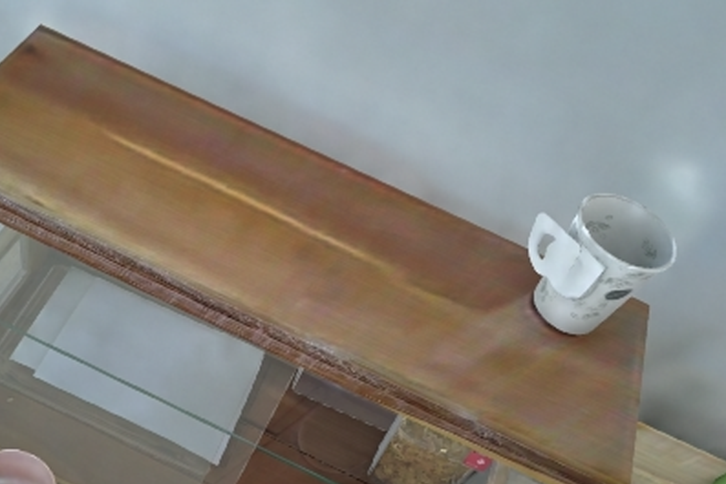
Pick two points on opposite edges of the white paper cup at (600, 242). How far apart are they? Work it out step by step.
Actual span ~ 10.7 cm
Edges: (534, 297), (645, 206)
Apparent span = sqrt((645 - 534)**2 + (297 - 206)**2) = 144 px
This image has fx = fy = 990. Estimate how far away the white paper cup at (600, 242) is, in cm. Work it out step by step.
Depth = focal length * actual span / apparent span = 990 * 10.7 / 144 = 73.6 cm
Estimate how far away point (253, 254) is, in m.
0.746
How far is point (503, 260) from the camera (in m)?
0.814
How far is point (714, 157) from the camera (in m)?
0.843
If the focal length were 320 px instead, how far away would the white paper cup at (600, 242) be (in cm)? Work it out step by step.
Depth = focal length * actual span / apparent span = 320 * 10.7 / 144 = 23.8 cm
